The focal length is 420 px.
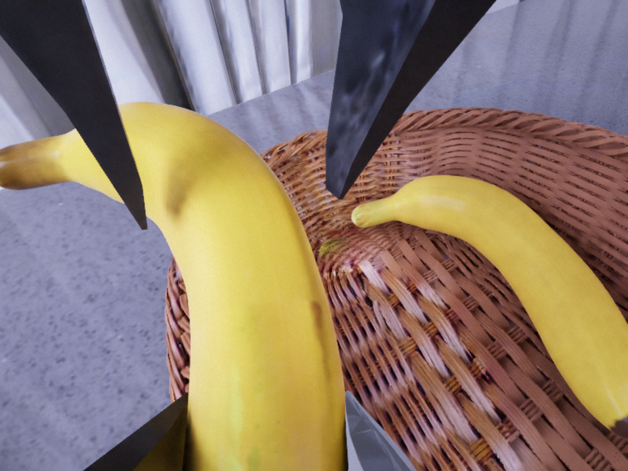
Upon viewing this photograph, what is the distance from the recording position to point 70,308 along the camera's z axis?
0.314m

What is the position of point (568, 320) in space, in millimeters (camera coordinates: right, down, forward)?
(120, 40, 197)

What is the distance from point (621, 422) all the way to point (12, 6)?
23.2cm

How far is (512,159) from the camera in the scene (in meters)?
0.302

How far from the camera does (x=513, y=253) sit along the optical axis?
237 mm

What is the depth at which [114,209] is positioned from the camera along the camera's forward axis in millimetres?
413

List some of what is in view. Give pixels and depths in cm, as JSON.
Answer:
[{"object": "yellow banana", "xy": [527, 257], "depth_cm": 22.9}]

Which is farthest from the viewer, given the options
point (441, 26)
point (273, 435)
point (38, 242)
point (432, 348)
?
point (38, 242)

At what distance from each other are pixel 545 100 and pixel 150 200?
45.7 centimetres

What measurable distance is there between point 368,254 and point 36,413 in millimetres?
231

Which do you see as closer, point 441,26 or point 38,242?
point 441,26

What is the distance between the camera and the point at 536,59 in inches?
21.20

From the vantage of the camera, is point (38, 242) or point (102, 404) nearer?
point (102, 404)

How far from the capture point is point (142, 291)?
317 mm

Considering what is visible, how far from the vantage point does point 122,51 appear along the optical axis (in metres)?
0.483

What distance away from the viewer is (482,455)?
0.192 metres

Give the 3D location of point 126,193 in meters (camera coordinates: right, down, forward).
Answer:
(-0.047, -0.011, 0.105)
